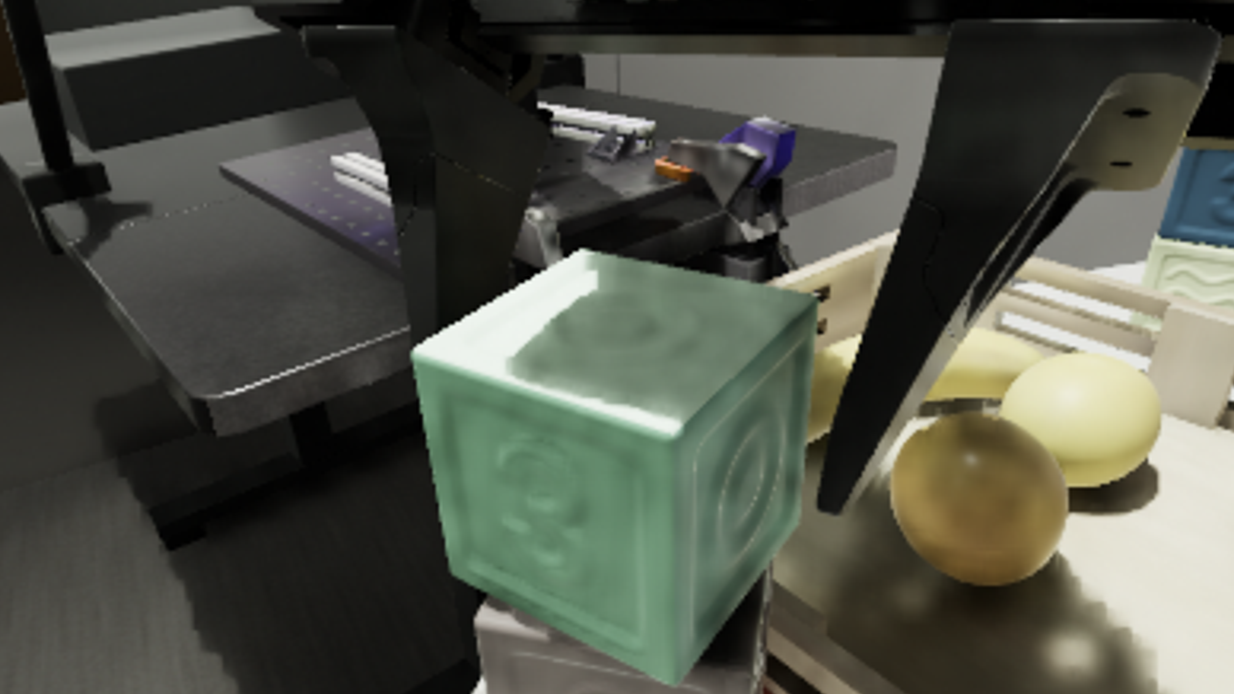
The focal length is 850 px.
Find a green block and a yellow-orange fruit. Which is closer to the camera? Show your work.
Green block: at (605, 482), depth ≈ 13.4 cm
Yellow-orange fruit: at (968, 472), depth ≈ 27.5 cm
Comparison: 13.4 < 27.5
Closer to the camera: green block
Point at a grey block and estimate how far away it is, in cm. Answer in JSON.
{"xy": [554, 686], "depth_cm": 16.9}
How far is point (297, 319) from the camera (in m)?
0.508
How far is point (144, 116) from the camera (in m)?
0.961
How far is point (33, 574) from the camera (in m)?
1.478
